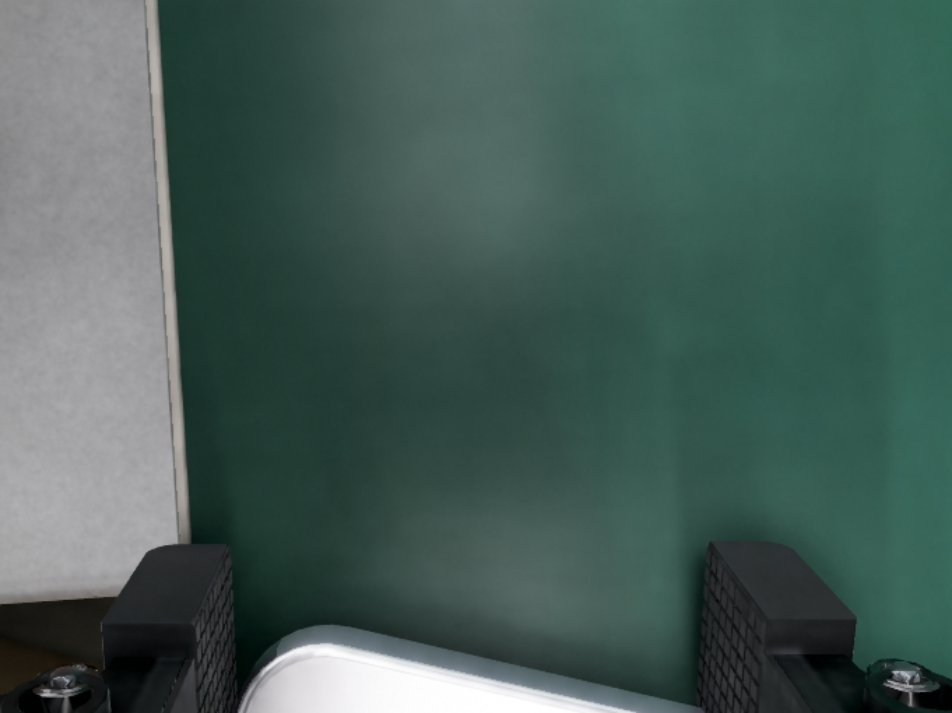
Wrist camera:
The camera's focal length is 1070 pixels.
| pixel (527, 515) in-plane TCP correction (millimeters; count left and up as positive) | -6, 10 |
| pixel (884, 27) along-axis offset from the gripper tips (millimeters) | 19 |
| Vertical TCP aim correction toward pixel (884, 27) (wrist cam) | up |
| pixel (777, 510) distance (gripper tips) (millimeters) | 35 |
| pixel (527, 515) along-axis offset from the gripper tips (millimeters) | 9 |
| pixel (884, 27) lateral offset from the jaws (millimeters; count left as positive) | -42 |
